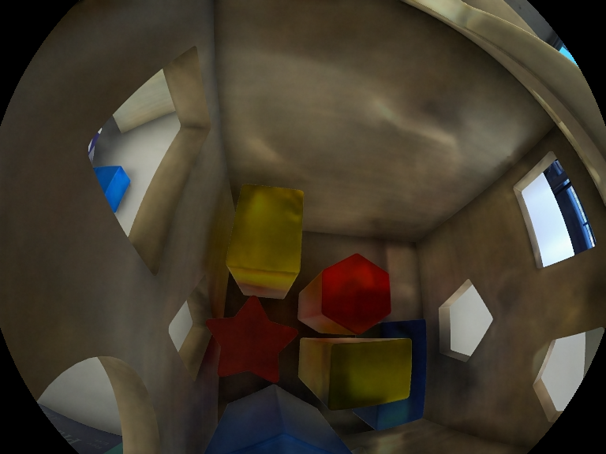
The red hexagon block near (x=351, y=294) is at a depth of 6.6 cm.
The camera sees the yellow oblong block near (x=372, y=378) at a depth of 5.3 cm.
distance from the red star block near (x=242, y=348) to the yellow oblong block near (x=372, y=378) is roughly 4.2 cm
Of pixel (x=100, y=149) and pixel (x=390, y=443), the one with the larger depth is pixel (x=100, y=149).
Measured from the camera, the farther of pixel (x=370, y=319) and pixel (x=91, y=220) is pixel (x=370, y=319).
